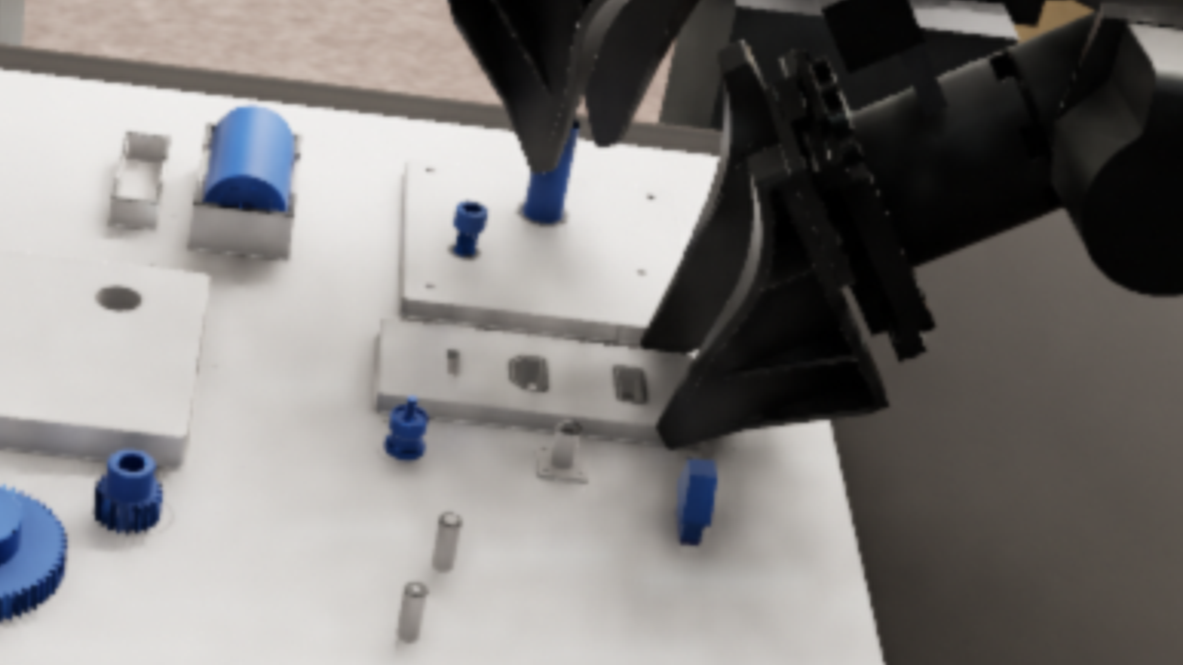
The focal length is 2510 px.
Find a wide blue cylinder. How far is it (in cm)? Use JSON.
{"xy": [231, 179], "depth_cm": 95.2}
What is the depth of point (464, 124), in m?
1.089
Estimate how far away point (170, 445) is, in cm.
84.3
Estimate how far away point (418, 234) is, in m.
0.979
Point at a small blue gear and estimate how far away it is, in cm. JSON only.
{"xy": [121, 491], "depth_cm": 81.0}
